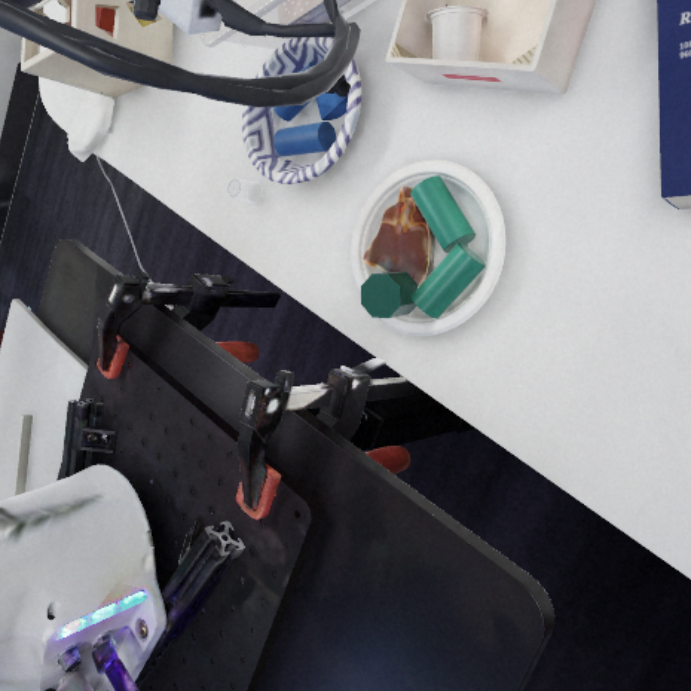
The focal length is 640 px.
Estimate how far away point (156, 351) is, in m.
0.594
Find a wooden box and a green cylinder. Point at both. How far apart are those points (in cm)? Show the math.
Wooden box: at (526, 28), depth ≈ 51.7 cm
Green cylinder: at (449, 283), depth ≈ 51.6 cm
Difference across the image ≈ 21.6 cm
Depth difference = 51.7 - 51.6 = 0.1 cm
Total distance = sqrt(difference across the image^2 + depth difference^2) = sqrt(21.6^2 + 0.1^2) = 21.6 cm
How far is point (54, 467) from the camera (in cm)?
69.1
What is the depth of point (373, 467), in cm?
43.3
